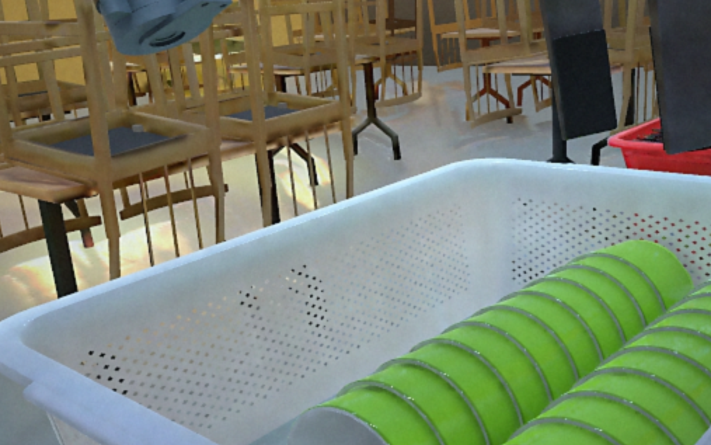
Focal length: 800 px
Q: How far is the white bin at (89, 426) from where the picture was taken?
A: That's 37.8 cm.
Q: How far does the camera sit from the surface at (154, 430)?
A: 36.5 cm or so.
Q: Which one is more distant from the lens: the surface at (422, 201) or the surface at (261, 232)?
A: That would be the surface at (422, 201).
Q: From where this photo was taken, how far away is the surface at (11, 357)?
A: The camera is 46.0 cm from the surface at (11, 357).
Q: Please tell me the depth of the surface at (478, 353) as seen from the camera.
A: That's 51.4 cm.
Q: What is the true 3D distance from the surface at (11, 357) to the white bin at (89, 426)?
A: Roughly 10.9 cm in a straight line.
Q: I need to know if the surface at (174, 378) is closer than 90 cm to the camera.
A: Yes
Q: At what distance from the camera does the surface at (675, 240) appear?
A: That's 70.7 cm.
